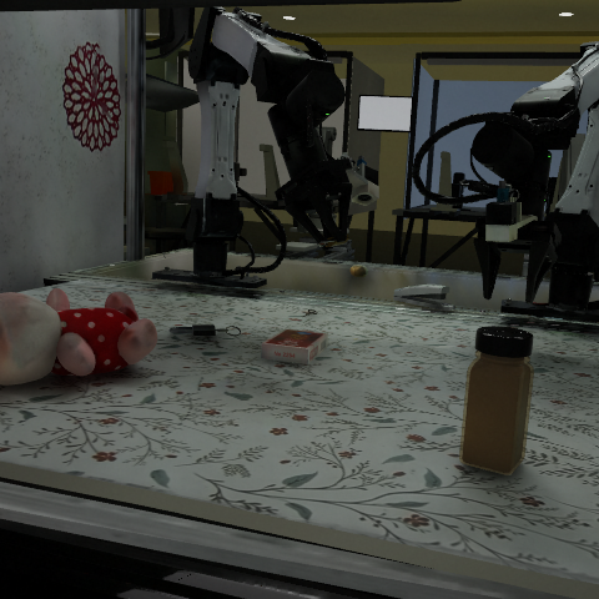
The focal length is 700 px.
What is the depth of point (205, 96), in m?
1.180
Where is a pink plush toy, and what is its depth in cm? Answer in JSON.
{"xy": [89, 340], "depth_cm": 71.9}
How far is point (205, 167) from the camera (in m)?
1.202
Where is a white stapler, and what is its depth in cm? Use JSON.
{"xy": [409, 291], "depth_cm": 120.4}
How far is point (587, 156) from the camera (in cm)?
108.0
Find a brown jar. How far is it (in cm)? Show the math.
Location: (506, 442)
Edge pixels: (489, 470), (502, 357)
Apparent size = sqrt((502 - 489)**2 + (470 - 357)**2) = 114 px
Physical size ~ 8.9 cm
Depth = focal length * physical size / apparent size = 700 * 8.9 / 114 = 54.6 cm
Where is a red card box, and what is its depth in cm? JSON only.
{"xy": [290, 345], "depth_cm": 82.3}
